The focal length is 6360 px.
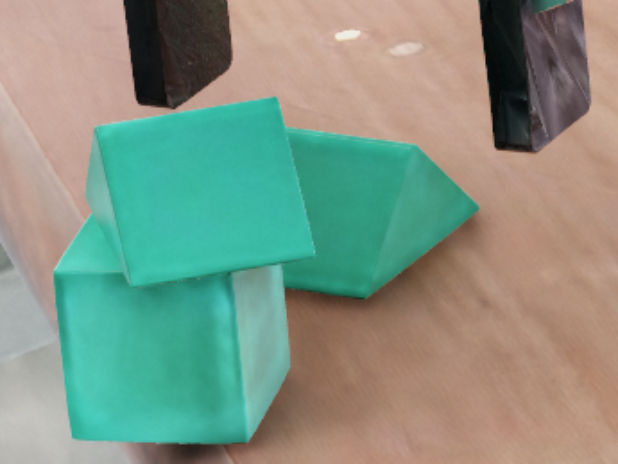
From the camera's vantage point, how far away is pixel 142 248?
982mm

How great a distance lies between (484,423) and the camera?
99.5cm

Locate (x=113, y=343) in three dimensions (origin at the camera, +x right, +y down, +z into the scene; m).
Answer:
(-0.030, 0.017, 0.992)

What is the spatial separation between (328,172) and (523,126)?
40 mm

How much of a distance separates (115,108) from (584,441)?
0.175m

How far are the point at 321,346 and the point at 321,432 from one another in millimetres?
33

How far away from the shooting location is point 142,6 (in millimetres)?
1061

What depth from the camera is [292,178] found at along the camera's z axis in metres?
0.989

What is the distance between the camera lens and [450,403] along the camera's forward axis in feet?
3.292

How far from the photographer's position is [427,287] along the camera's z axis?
3.435ft

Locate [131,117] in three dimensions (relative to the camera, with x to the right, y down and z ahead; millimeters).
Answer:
(-31, -20, 1129)

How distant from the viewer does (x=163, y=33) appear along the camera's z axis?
3.484ft

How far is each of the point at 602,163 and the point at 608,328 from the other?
7.0 cm

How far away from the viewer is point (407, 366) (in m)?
1.018
